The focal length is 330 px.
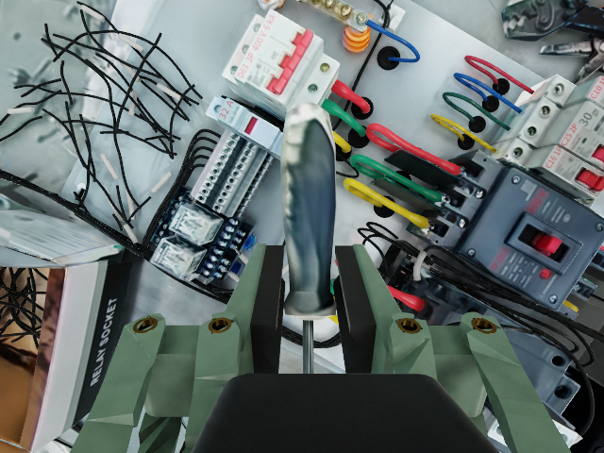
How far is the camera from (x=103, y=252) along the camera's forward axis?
290 mm

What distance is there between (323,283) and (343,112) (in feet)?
0.602

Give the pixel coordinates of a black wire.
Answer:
(588, 421)

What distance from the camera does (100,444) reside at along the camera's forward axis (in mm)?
59

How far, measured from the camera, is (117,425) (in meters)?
0.063

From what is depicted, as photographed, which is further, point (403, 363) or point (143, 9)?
point (143, 9)

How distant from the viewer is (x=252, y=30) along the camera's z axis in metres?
0.252

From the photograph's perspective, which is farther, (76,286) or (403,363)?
(76,286)

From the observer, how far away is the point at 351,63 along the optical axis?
29.6 cm

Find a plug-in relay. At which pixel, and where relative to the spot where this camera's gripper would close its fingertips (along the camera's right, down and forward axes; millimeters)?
[190,224], offset (-86, -20, 101)

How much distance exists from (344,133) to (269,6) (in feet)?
0.420

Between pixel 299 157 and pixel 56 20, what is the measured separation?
33.9 centimetres

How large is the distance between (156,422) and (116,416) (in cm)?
3.5

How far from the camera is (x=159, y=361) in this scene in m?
0.085

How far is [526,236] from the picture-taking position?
0.237 m

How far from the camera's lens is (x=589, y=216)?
0.236 m

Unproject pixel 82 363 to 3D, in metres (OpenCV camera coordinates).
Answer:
(-0.176, 0.110, 0.266)

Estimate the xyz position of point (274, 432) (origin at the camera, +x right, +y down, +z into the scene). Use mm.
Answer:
(-2, 16, 25)

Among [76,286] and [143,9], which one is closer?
[76,286]
